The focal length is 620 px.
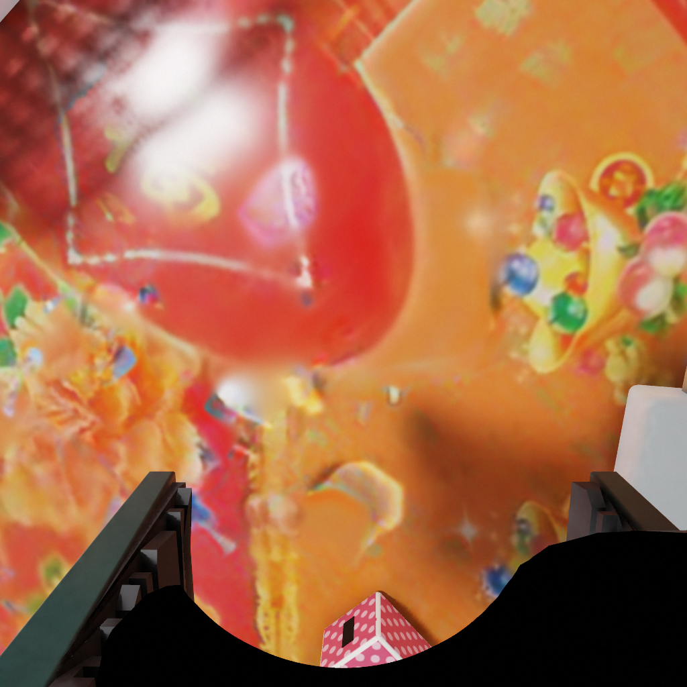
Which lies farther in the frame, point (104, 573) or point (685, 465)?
point (685, 465)

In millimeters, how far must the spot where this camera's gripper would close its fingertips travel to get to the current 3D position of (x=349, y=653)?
131

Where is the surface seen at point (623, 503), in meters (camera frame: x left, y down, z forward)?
(-0.039, 0.022, 0.086)

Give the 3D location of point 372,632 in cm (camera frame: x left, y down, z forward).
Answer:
(-1.0, 9.7, 20.8)

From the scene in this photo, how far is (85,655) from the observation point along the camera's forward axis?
0.06 meters

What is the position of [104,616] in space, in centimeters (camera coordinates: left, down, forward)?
(2.5, 2.9, 6.5)

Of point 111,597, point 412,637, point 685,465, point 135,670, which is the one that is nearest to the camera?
point 135,670

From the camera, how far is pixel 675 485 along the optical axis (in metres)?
0.20

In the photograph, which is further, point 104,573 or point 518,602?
point 104,573

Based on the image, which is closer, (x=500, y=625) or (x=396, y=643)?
(x=500, y=625)

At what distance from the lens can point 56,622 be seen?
6.3 centimetres

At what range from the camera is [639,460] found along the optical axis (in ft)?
0.64

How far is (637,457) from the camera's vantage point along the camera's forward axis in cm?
19.7

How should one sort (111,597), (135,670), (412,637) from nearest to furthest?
(135,670) → (111,597) → (412,637)

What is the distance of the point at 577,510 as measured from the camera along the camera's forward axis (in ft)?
0.30

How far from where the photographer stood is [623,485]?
0.09 metres

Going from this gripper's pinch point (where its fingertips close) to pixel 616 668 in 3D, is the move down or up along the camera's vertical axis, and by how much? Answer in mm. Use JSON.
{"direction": "up", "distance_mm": 23}

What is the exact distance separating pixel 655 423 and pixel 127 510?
166 mm

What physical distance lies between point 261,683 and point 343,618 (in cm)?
23.3

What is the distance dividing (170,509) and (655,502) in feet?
0.56

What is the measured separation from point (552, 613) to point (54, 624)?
6.2 cm

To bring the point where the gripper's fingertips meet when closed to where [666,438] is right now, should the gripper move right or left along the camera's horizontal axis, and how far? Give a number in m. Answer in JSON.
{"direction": "right", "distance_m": 0.095}

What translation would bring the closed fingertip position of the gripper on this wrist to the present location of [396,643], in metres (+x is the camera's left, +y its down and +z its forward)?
(-0.012, 0.070, 0.113)

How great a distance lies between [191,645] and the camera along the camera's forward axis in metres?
0.02

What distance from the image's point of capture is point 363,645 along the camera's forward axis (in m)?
0.21
